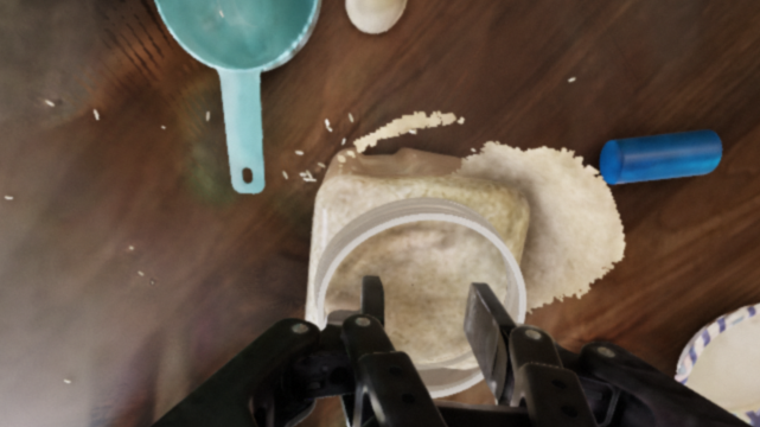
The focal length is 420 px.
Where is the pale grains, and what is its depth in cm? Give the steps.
Position in the image: (575, 221)
Edges: (503, 144), (590, 287)
Span in the image = sqrt((590 - 503)**2 + (287 - 144)**2) = 167 px
Physical span ~ 7.3 cm
Distance from the camera = focal length * physical span / span in the image = 420 * 7.3 / 167 = 18.4 cm
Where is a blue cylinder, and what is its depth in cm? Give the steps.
Position in the image: (636, 167)
Edges: (658, 134), (663, 179)
Span in the image = sqrt((663 - 658)**2 + (179 - 134)**2) = 45 px
Physical span ~ 2.9 cm
Distance from the camera = focal length * physical span / span in the image = 420 * 2.9 / 45 = 27.1 cm
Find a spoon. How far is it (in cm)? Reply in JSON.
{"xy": [366, 10], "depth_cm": 27.0}
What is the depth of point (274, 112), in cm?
29.5
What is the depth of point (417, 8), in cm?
27.0
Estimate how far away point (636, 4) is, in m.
0.264
